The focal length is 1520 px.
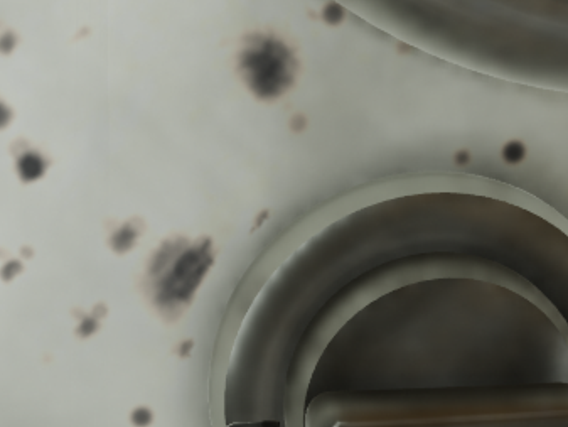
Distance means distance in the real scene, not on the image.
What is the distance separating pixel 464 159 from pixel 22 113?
0.052m

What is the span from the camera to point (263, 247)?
0.181 meters

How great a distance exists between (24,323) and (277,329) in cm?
3.0

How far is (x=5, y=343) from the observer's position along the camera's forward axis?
179 millimetres

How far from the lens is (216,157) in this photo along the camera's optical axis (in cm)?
17.7

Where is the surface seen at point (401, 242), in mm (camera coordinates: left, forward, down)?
(-14, 178, 3)

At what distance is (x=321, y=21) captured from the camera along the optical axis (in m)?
0.175

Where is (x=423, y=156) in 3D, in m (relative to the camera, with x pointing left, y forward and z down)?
(-0.017, 0.181, -0.007)

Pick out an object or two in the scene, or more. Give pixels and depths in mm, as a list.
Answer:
- stove knob (440, 360): 175 mm

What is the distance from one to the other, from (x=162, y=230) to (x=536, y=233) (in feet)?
0.144

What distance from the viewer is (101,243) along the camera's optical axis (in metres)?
0.178

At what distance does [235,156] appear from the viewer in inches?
7.00

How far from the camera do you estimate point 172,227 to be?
0.179 meters

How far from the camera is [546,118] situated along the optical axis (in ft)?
0.598
